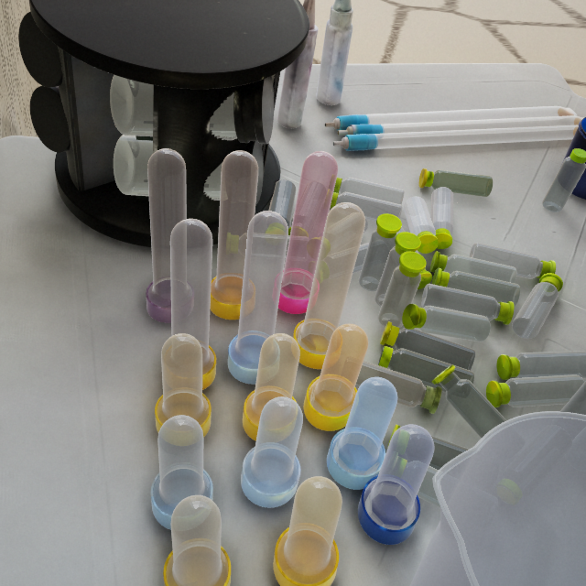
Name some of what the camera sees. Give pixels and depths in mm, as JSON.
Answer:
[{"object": "tall tube", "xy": [320, 305], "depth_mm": 370}, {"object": "black disc", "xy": [42, 106], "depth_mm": 449}]

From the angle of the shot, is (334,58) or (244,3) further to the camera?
(334,58)

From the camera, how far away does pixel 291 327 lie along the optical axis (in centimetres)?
43.1

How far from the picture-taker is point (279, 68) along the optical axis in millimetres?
393

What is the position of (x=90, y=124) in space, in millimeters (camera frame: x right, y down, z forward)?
(-144, -119, 437)

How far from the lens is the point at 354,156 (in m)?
0.583

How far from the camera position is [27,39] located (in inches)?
16.27

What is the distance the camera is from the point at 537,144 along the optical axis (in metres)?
0.639

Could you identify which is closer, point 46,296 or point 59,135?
point 46,296

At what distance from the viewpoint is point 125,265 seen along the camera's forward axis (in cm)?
45.2

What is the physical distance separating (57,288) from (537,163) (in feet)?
1.526

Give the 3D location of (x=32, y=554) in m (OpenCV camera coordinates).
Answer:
(-0.131, 0.132, 0.310)

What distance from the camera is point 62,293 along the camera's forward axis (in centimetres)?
42.6

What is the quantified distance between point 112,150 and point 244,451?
0.250 m

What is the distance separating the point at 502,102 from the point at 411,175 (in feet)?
0.658

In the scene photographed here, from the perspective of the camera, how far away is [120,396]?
37.7 centimetres

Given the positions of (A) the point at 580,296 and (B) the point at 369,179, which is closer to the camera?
(A) the point at 580,296

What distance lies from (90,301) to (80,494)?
0.458 feet
